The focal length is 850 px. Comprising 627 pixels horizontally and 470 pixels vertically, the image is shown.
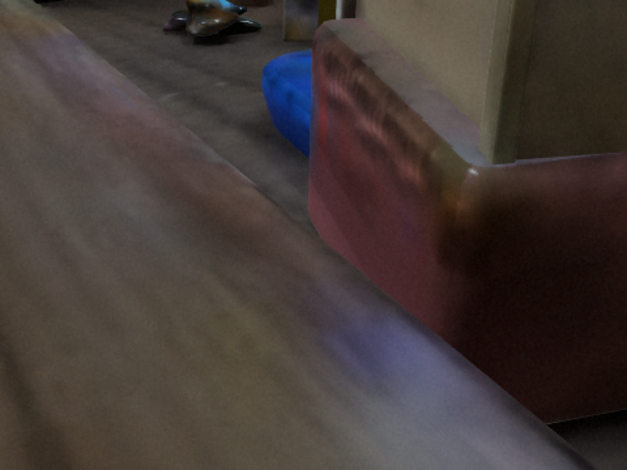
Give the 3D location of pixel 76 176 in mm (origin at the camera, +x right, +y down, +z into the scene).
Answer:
(-48, -12, 172)

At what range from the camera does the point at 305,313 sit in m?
0.131

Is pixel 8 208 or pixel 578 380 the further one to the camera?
pixel 578 380

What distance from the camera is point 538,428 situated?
0.109m

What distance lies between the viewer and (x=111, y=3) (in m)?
0.666

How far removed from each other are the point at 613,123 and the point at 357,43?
0.336 ft

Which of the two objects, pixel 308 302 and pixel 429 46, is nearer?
pixel 308 302

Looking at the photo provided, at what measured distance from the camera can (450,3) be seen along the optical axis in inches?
8.77

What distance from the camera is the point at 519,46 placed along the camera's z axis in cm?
18.1

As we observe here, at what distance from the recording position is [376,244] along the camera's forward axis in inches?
9.96

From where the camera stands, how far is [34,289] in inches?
5.30

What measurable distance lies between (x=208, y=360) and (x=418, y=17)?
0.515ft

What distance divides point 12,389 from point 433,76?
160 millimetres

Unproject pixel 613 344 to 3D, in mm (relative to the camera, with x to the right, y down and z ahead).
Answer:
(79, 29, 226)

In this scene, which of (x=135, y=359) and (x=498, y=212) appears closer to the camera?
(x=135, y=359)

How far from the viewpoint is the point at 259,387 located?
0.115m

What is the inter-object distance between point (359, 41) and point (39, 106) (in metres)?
0.113

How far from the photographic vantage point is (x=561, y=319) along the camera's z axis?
216 mm

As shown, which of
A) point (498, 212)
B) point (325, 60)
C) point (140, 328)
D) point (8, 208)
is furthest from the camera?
point (325, 60)

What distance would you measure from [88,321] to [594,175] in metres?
0.125

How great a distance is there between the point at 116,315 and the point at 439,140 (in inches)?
4.17

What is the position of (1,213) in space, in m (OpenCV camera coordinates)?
(-0.058, -0.004, 0.157)

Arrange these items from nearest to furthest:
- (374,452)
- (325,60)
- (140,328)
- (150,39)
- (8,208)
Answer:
(374,452) < (140,328) < (8,208) < (325,60) < (150,39)
